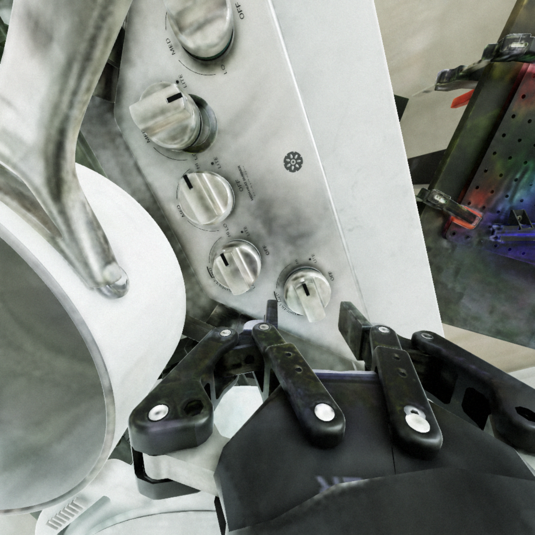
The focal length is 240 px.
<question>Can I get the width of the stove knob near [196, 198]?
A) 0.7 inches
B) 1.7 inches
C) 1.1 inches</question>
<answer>B</answer>
